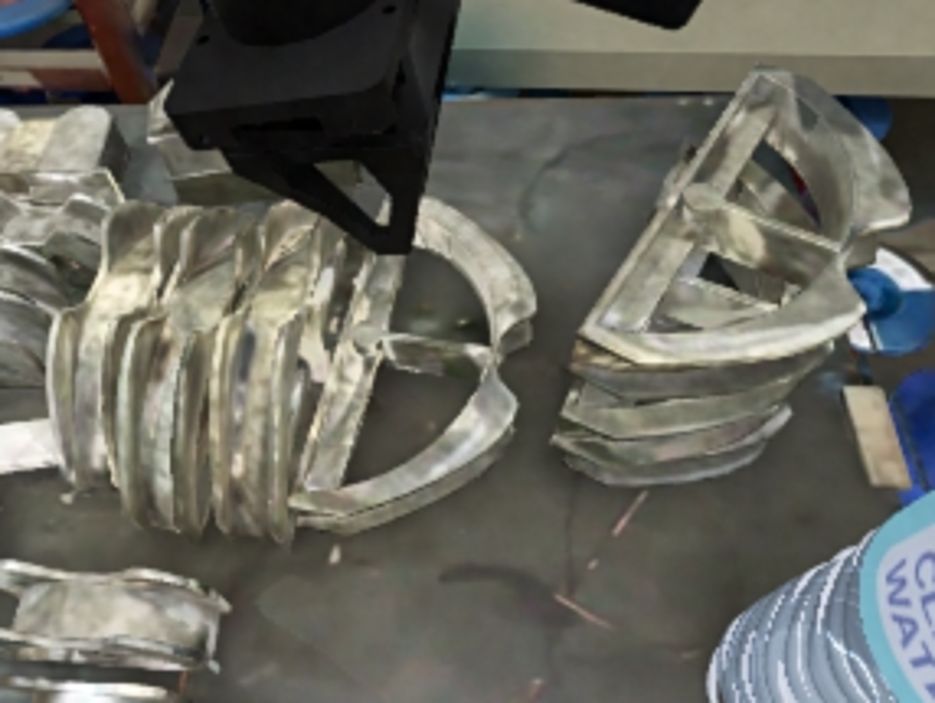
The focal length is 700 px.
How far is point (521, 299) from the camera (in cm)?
35.7
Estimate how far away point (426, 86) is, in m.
0.202
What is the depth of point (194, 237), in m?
0.330
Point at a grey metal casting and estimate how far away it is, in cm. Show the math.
Position in the image: (501, 276)
Edges: (336, 352), (516, 410)
Size in the image = √((516 - 336)² + (410 - 352)²) = 189 px
Real size ≈ 9.2 cm
Depth = focal length × real size / size in the image = 700 × 9.2 / 189 = 34.1 cm
